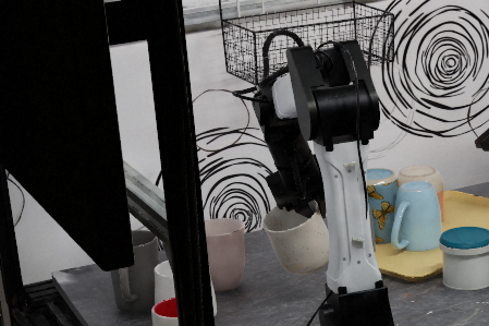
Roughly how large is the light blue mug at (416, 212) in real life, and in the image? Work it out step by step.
Real size ≈ 12.4 cm
Opposite edges: (416, 180), (416, 251)
Size in the image = 251 − 180 = 71 px
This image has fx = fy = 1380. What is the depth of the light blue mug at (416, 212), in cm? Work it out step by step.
Depth = focal length × real size / size in the image = 1380 × 12.4 / 71 = 241.0 cm
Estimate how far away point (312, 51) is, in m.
1.74
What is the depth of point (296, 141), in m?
2.00
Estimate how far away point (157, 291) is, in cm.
211.2
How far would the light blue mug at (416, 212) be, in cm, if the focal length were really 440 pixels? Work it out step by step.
Depth = focal length × real size / size in the image = 440 × 12.4 / 71 = 76.8 cm
